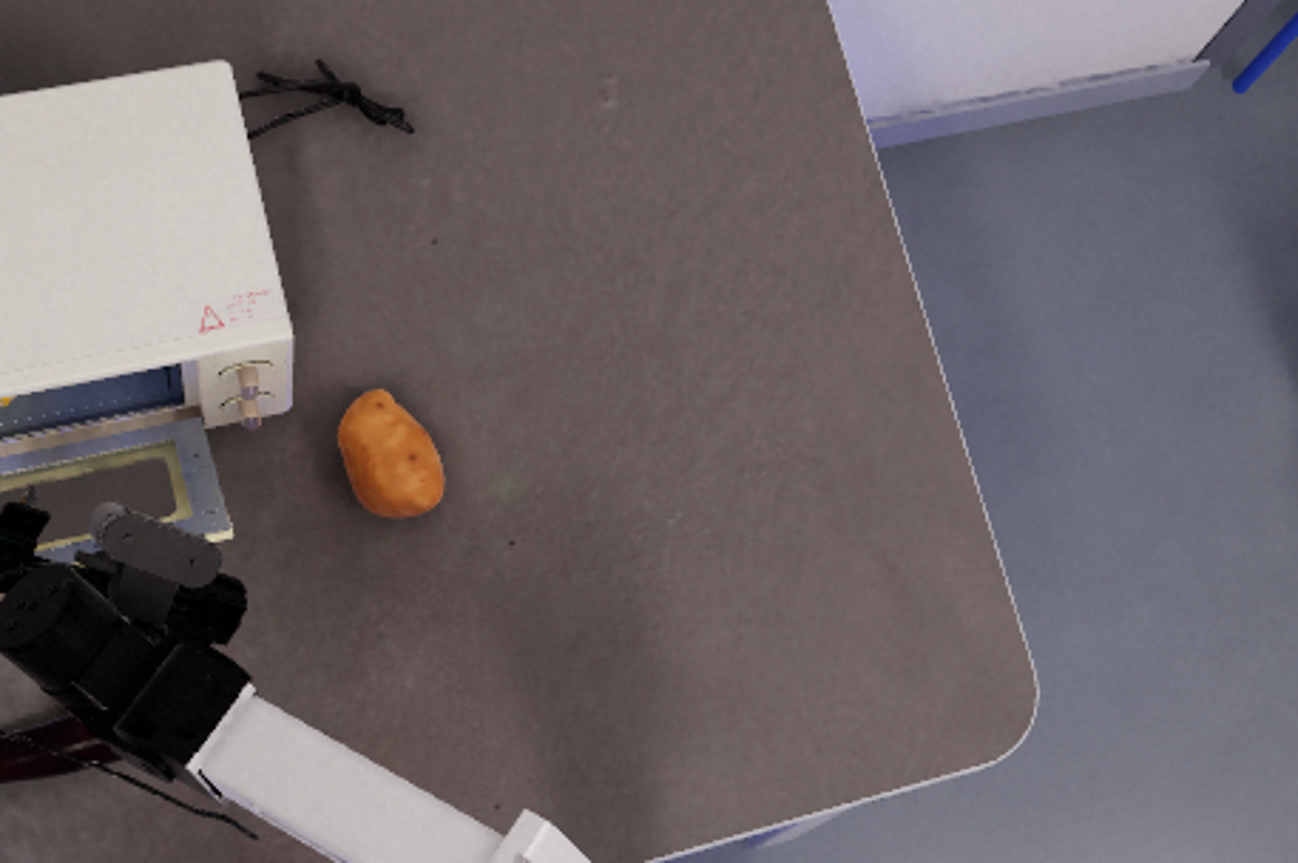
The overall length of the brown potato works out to 0.1 meters.
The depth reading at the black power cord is 1.8 meters.
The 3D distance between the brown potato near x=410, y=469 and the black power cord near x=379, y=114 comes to 0.3 meters.
